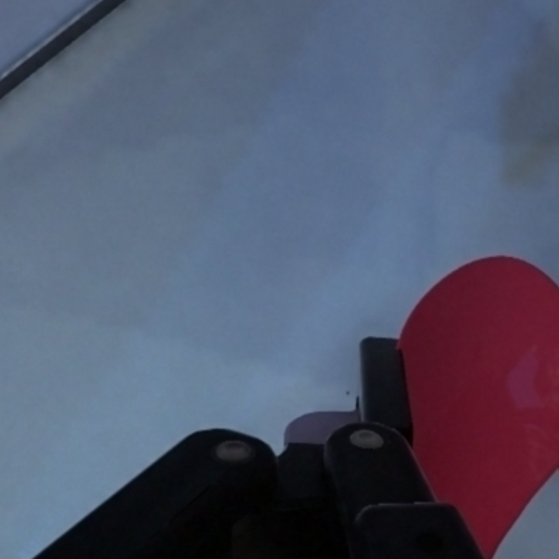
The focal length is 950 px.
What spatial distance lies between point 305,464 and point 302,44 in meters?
0.083

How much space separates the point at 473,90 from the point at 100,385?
10.1 centimetres

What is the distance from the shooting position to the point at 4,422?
0.704 ft

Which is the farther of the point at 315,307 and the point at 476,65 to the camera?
the point at 315,307

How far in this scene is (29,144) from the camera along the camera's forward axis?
190 millimetres

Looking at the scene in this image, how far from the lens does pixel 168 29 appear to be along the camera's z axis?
7.06 inches

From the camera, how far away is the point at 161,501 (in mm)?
114

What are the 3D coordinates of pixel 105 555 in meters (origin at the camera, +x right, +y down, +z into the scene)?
(-0.019, 0.030, 0.103)

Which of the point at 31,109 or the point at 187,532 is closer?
the point at 187,532

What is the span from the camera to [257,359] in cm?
20.3

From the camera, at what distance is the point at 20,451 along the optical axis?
0.217 meters

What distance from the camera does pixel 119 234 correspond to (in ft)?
0.640

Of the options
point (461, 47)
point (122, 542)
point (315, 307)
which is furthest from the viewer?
point (315, 307)

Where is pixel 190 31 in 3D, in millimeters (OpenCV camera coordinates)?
(-17, -47, 179)

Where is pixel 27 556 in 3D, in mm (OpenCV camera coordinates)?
(-61, 67, 229)

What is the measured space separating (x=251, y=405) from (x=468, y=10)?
93 millimetres

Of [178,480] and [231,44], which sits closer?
[178,480]

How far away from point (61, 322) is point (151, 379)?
0.023m

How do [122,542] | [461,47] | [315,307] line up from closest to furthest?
[122,542], [461,47], [315,307]

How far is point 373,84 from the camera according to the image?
179 millimetres

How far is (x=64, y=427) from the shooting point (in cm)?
21.4

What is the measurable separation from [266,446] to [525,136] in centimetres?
8.7
